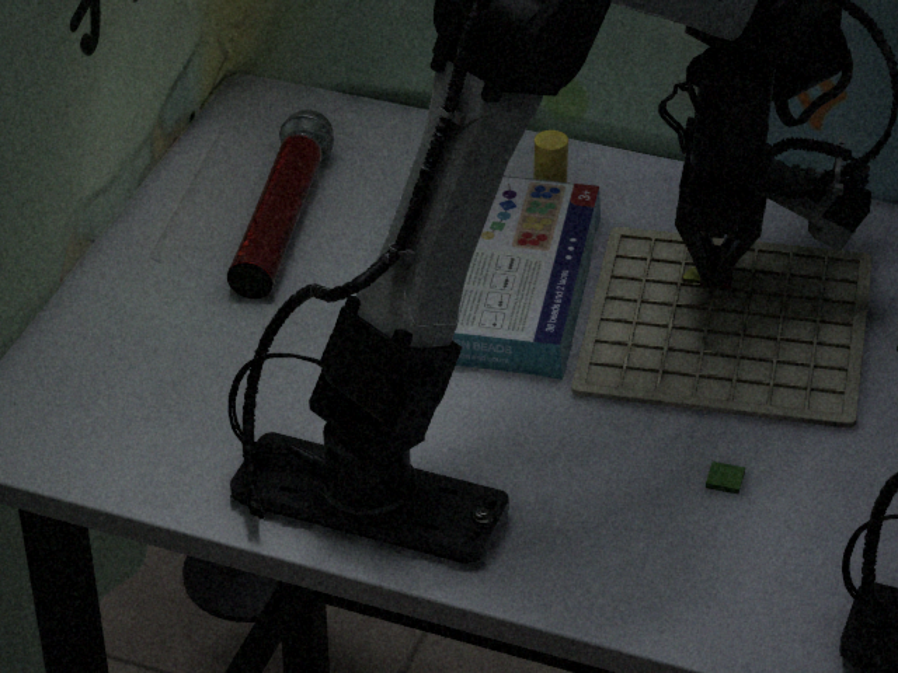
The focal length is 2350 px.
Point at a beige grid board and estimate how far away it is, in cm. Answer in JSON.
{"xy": [804, 309], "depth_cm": 190.5}
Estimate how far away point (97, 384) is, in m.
1.85
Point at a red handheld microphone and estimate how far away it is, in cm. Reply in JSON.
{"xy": [264, 227], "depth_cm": 194.5}
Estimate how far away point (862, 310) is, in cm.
189.7
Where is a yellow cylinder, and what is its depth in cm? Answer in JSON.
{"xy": [556, 140], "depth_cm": 200.3}
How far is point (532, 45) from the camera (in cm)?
153.8
